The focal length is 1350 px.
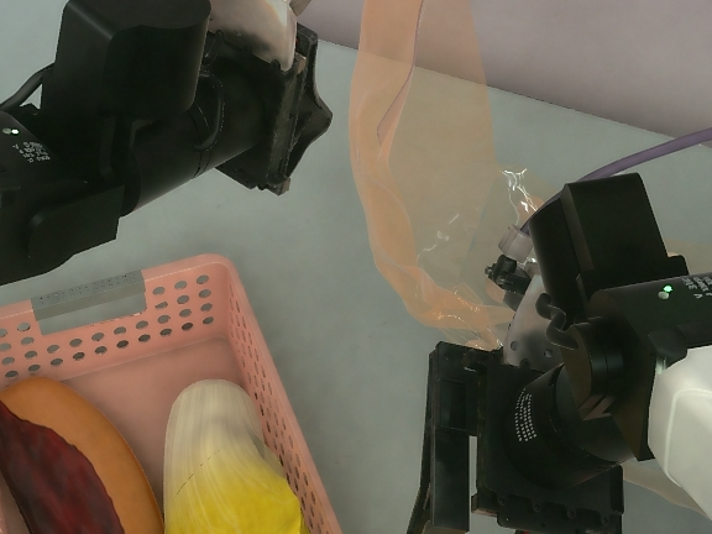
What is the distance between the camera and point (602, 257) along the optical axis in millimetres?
621

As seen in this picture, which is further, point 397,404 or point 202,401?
point 397,404

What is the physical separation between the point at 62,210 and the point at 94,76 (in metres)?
0.066

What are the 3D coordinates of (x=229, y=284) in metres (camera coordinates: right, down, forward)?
(-0.091, 0.013, 0.972)

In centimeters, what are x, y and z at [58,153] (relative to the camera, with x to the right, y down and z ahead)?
(-15.1, -5.8, 68.3)

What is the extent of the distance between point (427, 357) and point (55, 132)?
426mm

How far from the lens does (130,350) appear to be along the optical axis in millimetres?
1005

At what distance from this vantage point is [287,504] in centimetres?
81.3

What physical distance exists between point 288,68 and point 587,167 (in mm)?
480

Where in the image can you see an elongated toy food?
(45, 439)

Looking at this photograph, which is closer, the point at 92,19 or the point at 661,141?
the point at 92,19

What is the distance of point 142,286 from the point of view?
95.9cm

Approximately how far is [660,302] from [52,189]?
0.933ft

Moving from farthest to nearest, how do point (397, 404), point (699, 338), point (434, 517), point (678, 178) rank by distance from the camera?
point (678, 178), point (397, 404), point (434, 517), point (699, 338)

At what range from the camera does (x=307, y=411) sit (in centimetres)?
99.3

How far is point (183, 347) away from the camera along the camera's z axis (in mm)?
1021

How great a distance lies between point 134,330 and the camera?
99.0 centimetres

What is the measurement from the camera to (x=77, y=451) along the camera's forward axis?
3.042 ft
